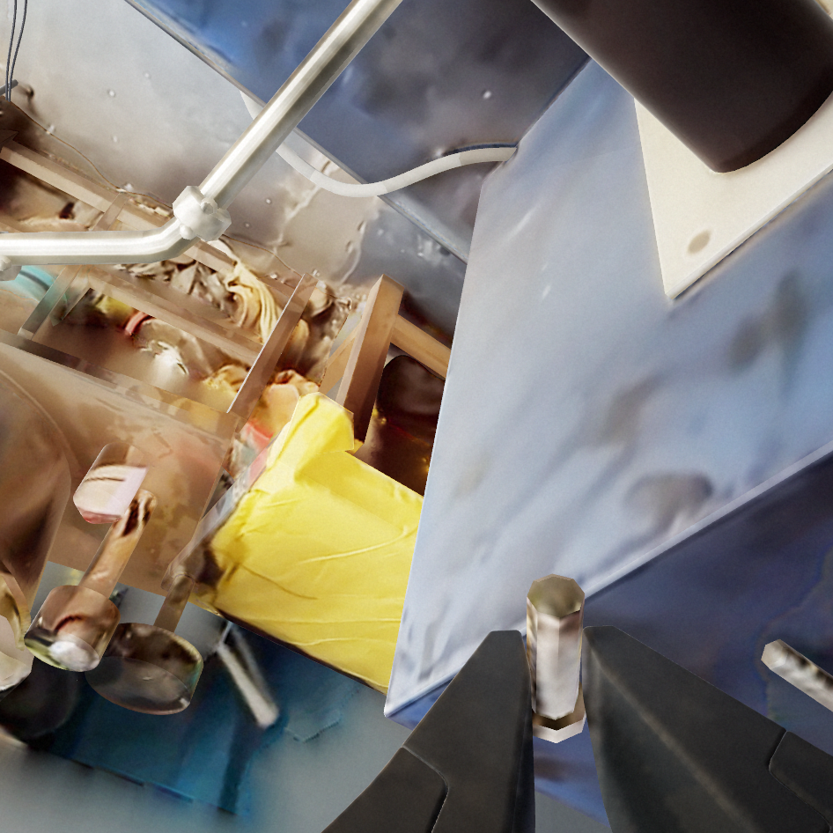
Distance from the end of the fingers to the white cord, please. Approx. 281 mm.
